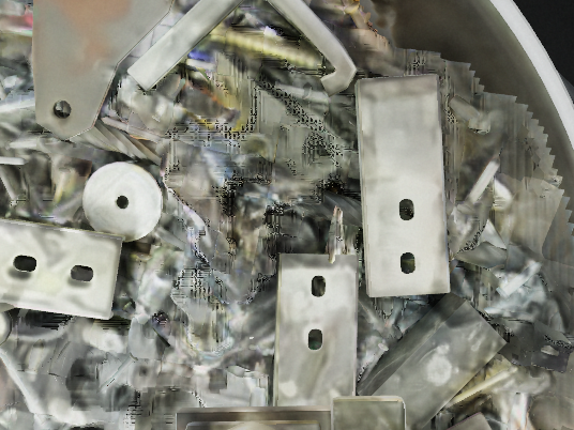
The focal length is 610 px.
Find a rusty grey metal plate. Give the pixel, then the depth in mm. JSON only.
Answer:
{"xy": [76, 51], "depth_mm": 145}

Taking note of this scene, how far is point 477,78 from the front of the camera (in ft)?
0.507

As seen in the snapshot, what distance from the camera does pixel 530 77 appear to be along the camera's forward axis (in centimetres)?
14.4

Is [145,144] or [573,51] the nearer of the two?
[145,144]

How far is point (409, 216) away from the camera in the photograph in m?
0.165

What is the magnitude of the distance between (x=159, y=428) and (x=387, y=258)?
7.1cm

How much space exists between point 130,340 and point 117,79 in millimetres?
67

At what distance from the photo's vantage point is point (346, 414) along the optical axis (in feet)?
0.364

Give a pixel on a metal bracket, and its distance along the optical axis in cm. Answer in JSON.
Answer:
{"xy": [317, 379], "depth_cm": 15.2}

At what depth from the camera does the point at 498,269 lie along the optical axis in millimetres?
164

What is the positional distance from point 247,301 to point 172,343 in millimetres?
25

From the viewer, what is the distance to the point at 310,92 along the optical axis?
161 millimetres

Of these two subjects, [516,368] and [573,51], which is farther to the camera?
[573,51]

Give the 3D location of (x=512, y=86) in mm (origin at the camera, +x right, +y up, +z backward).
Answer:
(55, 31, -148)

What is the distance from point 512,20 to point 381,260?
64 millimetres

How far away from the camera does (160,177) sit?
0.155 meters

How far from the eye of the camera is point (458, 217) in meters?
0.148

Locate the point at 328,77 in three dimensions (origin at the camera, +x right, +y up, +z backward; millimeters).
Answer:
(10, 33, -148)
